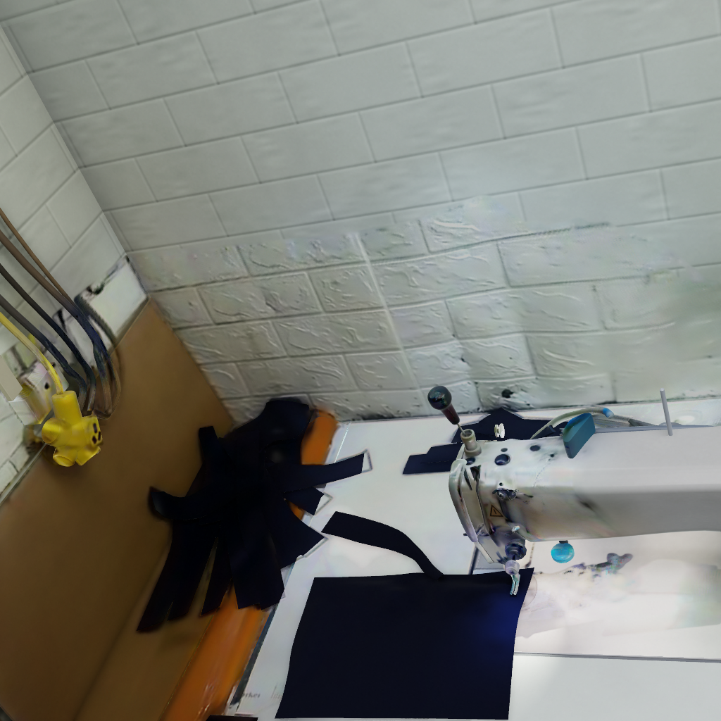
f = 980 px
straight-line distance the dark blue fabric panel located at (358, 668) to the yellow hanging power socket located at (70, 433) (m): 0.46
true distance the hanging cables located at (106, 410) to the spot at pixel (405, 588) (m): 0.47
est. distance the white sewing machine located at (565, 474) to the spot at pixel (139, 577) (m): 0.69
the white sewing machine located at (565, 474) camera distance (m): 1.00
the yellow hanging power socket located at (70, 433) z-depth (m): 1.22
